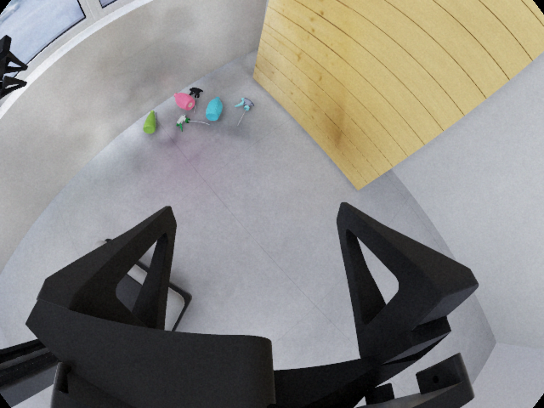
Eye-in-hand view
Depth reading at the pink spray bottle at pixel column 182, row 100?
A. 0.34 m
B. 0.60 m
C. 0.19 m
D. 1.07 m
D. 1.07 m
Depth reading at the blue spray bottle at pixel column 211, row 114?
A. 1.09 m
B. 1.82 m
A. 1.09 m
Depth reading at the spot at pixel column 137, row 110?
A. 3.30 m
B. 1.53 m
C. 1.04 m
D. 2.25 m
C. 1.04 m
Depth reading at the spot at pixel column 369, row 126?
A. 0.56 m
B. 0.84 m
B. 0.84 m
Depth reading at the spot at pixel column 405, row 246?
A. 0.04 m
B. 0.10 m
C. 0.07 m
C. 0.07 m
